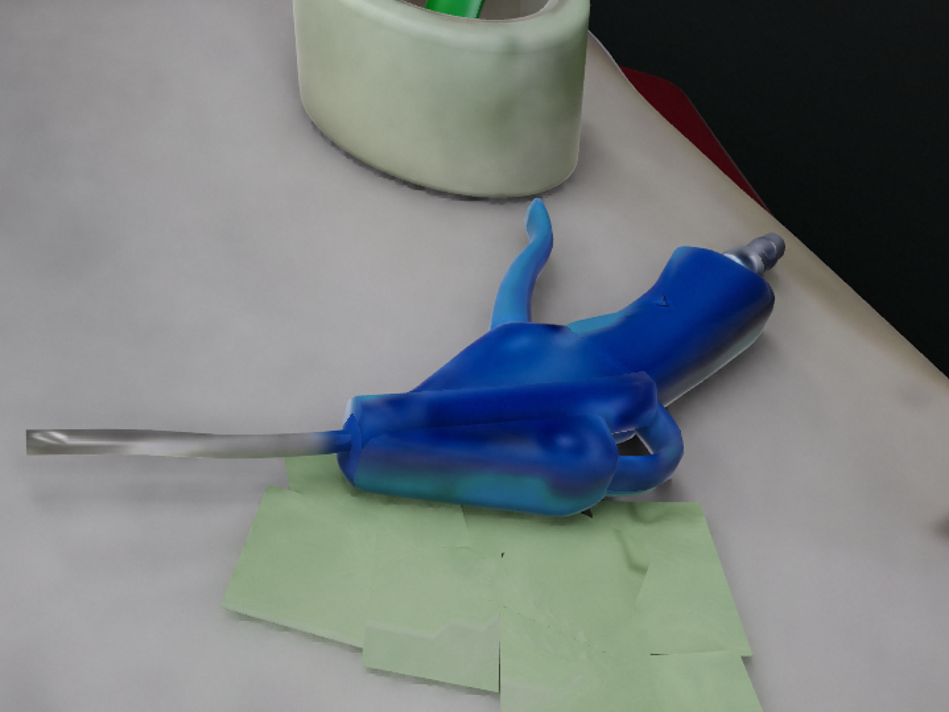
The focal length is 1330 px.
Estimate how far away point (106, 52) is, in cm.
48.8
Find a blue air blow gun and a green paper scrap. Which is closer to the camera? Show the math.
Blue air blow gun: pixel (609, 382), depth ≈ 36.7 cm
Green paper scrap: pixel (296, 569), depth ≈ 32.6 cm
Comparison: 32.6 < 36.7
Closer to the camera: green paper scrap
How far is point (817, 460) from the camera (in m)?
0.412
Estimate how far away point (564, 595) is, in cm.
34.1
